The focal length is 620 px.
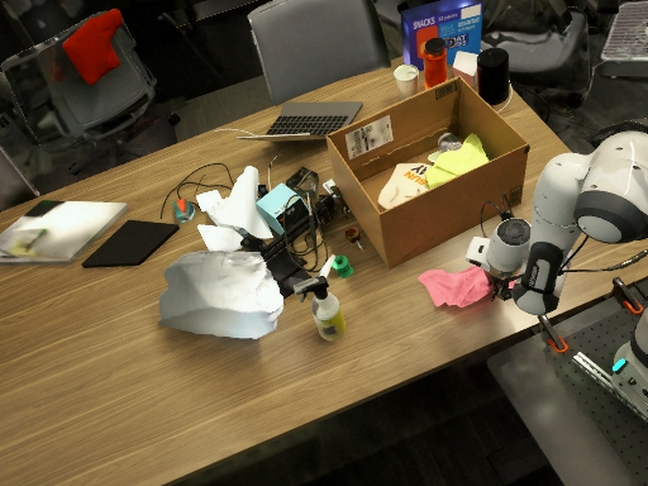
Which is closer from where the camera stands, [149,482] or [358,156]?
[149,482]

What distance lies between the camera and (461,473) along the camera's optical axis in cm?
210.9

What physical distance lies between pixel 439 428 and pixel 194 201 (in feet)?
3.89

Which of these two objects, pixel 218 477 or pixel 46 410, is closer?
pixel 46 410

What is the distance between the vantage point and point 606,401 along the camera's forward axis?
1.43m

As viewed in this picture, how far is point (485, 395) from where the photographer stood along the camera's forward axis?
225.4cm

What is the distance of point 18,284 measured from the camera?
6.764 feet

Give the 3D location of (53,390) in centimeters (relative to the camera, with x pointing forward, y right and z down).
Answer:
(179.2, -78.5, 42.8)

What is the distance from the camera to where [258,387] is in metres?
1.68

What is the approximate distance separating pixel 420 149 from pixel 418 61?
0.44 metres

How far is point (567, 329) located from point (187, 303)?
0.99 m

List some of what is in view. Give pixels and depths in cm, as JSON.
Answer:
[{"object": "pink cloth", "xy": [444, 286], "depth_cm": 174.7}, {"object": "laptop", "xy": [289, 124], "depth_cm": 226.2}, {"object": "orange bottle", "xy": [439, 65], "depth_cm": 205.4}, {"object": "tall black cylinder", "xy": [494, 86], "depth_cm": 210.1}, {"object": "flat black slab", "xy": [130, 241], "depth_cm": 205.7}, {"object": "silvery-white slab", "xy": [38, 239], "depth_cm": 213.2}]

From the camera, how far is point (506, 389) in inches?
59.29

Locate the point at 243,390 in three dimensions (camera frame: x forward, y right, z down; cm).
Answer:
(168.4, -21.9, 40.3)

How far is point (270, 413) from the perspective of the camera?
5.353 ft

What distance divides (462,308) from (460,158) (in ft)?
1.55

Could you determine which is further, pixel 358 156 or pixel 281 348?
pixel 358 156

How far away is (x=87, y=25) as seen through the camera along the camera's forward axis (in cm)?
244.5
